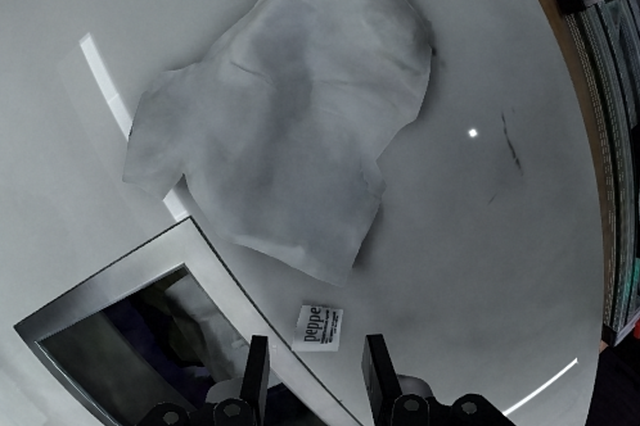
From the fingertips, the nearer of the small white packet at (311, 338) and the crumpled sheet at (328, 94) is the small white packet.
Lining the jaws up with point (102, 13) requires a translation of 9.8 cm left and 15.1 cm up.
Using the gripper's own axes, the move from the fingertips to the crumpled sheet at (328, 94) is 0.4 cm right, 10.7 cm up and 1.8 cm forward.
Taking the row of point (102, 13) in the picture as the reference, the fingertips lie below it.
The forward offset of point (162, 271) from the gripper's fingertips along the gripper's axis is 1.5 cm.
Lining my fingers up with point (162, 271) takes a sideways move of 7.2 cm left.
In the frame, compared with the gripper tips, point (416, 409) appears lower.
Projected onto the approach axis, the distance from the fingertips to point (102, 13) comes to 1.6 cm.
